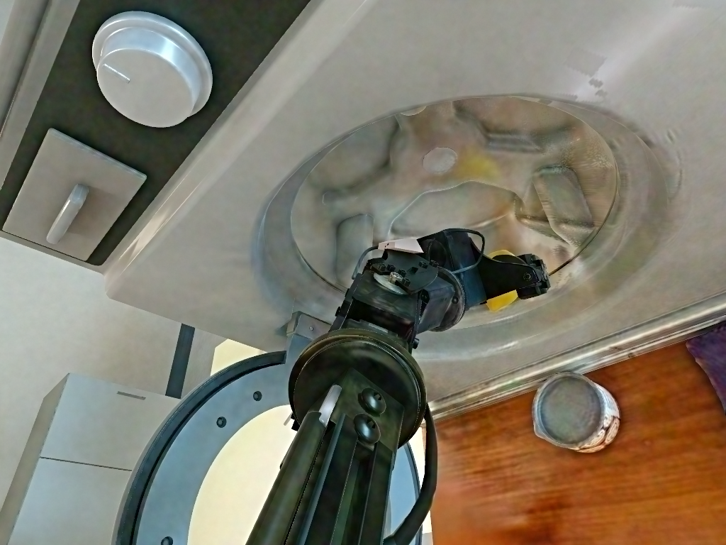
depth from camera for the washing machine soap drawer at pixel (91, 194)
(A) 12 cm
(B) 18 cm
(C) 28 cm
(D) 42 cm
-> (C) 28 cm
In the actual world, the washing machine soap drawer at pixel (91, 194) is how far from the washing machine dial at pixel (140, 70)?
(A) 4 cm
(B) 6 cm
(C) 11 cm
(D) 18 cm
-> (C) 11 cm
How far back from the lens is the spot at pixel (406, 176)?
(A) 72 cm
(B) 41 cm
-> (B) 41 cm
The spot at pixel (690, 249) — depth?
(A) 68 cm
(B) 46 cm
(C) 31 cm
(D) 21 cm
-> (C) 31 cm
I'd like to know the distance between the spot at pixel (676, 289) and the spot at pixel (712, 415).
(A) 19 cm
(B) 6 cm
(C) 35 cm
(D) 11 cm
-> (D) 11 cm
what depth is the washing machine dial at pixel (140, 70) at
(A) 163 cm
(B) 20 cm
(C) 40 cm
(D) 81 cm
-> (B) 20 cm
